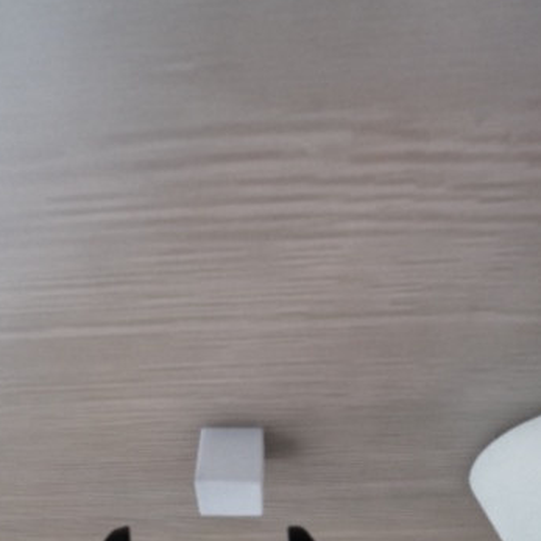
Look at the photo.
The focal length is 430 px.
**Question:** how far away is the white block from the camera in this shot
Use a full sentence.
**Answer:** From where the picture was taken, the white block is about 0.126 meters away.

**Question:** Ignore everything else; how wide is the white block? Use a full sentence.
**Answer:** The physical width of the white block comes out to 0.020 meters.

